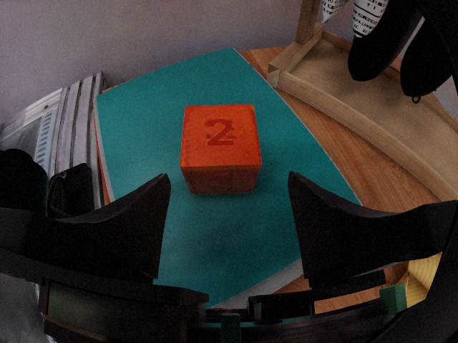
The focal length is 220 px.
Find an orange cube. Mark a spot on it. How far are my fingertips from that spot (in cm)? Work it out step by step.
Where the fingertips would meet: pixel (229, 171), depth ≈ 14.5 cm
Orange cube: pixel (208, 167), depth ≈ 15.7 cm
Ahead = object depth - fingertip depth = 15.7 - 14.5 = 1.2 cm
Right of the fingertips ≈ -1.5 cm
Down from the fingertips ≈ -0.3 cm
Distance = sqrt(ahead^2 + right^2 + down^2) = sqrt(1.2^2 + (-1.5)^2 + (-0.3)^2) = 1.9 cm
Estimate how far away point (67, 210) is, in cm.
19.1
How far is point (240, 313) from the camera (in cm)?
9.5
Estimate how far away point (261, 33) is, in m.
0.387
